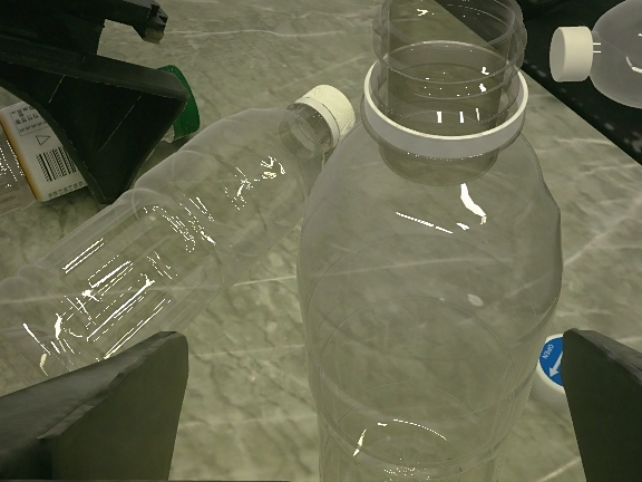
**Question:** I need to know if the clear bottle at (398, 257) is closer than 200mm to the camera. Answer yes or no.
**Answer:** yes

**Question:** Estimate the distance from the camera to the spot at pixel (71, 459). Report lengths in millimetres.
**Answer:** about 101mm

**Question:** What depth does the camera see the spot at pixel (593, 209) at? Report lengths in millimetres.
**Answer:** about 367mm

